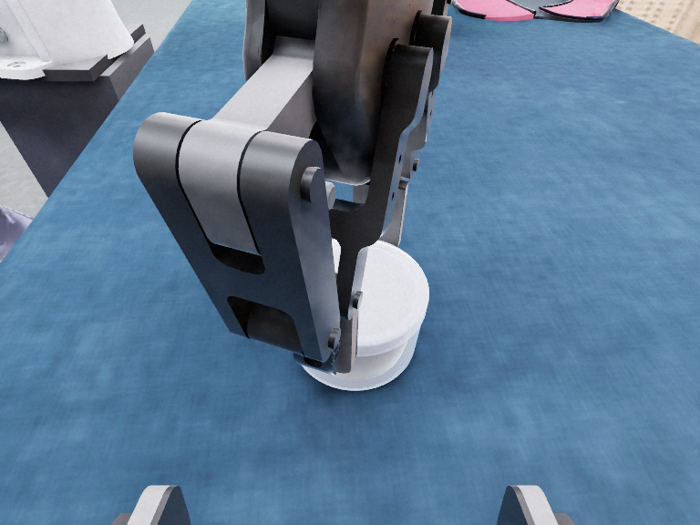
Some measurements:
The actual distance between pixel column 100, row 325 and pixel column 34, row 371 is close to 3.0 cm.
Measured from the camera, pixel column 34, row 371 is 17.4 cm away.
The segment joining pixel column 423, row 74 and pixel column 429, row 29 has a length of 2.7 cm.
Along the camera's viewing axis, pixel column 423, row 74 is 8.3 cm out.
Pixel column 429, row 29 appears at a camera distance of 10.1 cm.
